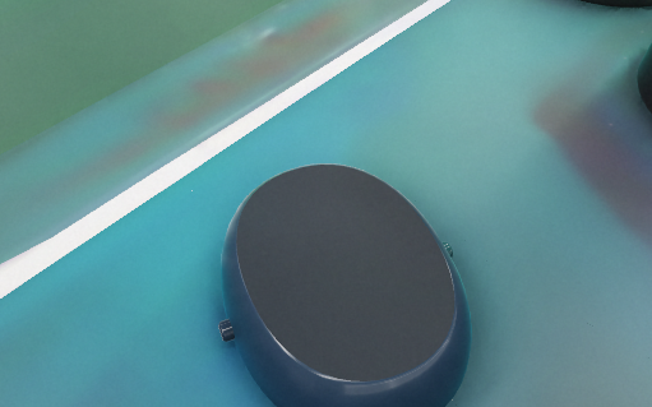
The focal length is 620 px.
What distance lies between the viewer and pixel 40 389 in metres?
0.191

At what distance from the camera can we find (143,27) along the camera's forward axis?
1.064ft

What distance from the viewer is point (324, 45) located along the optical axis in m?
0.305

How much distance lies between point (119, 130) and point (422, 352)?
166 millimetres

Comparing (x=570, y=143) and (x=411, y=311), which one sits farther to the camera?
(x=570, y=143)

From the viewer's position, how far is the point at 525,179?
246 mm

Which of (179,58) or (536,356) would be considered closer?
(536,356)

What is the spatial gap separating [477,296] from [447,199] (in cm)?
4.3

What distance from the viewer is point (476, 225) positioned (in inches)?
9.11

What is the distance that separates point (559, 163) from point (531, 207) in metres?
0.027

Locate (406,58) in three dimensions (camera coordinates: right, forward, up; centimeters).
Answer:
(3.8, 29.8, 7.0)

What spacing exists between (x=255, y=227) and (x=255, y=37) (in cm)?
14.3

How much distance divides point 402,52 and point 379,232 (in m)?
0.132

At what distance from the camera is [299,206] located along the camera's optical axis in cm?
20.7

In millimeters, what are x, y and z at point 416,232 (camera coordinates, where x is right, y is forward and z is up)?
(29, 199, -9)

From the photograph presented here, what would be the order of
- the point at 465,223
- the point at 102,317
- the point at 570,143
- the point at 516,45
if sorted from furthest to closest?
the point at 516,45, the point at 570,143, the point at 465,223, the point at 102,317

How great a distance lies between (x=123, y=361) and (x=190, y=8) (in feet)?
0.690

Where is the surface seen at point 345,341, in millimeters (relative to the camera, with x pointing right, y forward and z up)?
(5, 175, -38)

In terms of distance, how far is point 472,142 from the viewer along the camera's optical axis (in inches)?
10.23

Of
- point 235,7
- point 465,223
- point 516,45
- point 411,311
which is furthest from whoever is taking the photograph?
point 235,7

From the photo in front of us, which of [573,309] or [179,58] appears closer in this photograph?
[573,309]

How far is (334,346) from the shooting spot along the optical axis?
17.4cm

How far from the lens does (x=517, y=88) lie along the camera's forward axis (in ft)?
0.924
